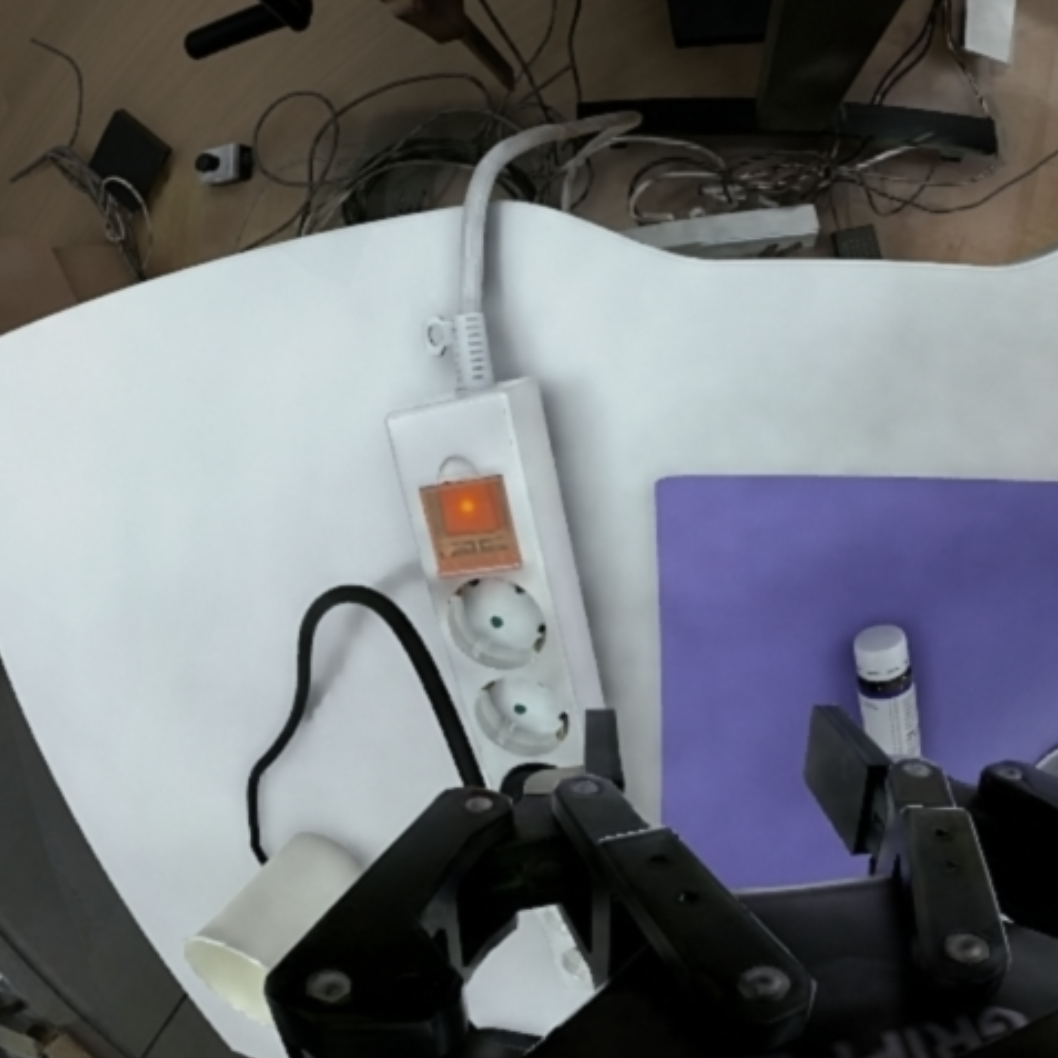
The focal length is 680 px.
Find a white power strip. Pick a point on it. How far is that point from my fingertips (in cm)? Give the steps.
Where the fingertips would meet: at (711, 739), depth ~ 16.4 cm
White power strip: at (475, 435), depth ~ 22.7 cm
Ahead = object depth - fingertip depth = 22.7 - 16.4 = 6.3 cm
Right of the fingertips ~ -6.9 cm
Down from the fingertips ~ -8.5 cm
Distance = sqrt(ahead**2 + right**2 + down**2) = sqrt(6.3**2 + (-6.9)**2 + (-8.5)**2) = 12.6 cm
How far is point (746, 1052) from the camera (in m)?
0.06
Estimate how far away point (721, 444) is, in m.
0.25
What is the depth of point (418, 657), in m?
0.21
